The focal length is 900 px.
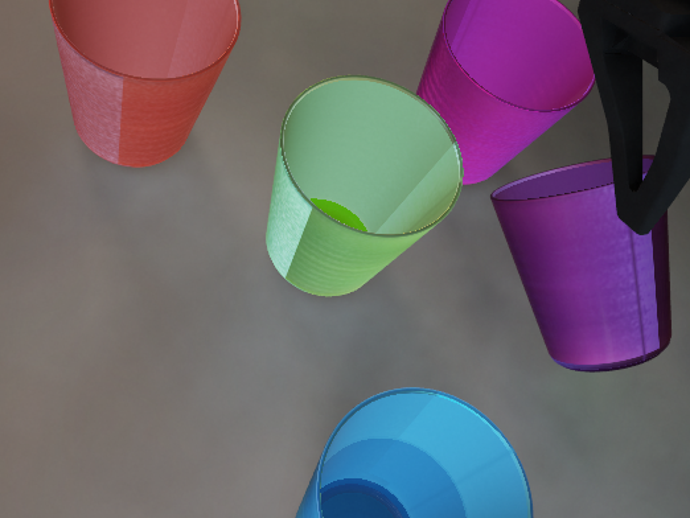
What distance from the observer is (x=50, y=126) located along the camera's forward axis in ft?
1.350

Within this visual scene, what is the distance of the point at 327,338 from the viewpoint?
15.86 inches

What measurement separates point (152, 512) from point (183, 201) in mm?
141

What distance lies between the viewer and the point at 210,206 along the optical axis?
1.366 feet

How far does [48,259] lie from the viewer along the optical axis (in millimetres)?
382

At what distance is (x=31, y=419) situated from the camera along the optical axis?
0.351 m

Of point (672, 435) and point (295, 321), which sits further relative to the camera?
point (672, 435)

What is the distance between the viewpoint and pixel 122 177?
0.410m

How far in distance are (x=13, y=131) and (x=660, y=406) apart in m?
0.331

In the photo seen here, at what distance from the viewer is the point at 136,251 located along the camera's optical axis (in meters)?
0.396

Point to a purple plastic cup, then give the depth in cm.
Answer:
[598,263], 37.0 cm

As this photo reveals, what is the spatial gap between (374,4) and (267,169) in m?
0.133

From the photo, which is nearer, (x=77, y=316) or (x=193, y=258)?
(x=77, y=316)

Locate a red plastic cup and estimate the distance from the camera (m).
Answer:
(150,24), 0.406 m

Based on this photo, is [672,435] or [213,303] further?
[672,435]

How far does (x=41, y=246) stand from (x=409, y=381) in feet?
0.565

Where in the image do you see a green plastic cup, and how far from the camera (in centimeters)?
[343,149], 40.3 centimeters

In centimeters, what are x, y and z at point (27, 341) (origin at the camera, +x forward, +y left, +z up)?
(36.4, 13.0, -3.4)

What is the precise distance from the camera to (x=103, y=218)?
1.306ft

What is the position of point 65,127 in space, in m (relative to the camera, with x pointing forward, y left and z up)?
(0.413, 0.130, 0.061)
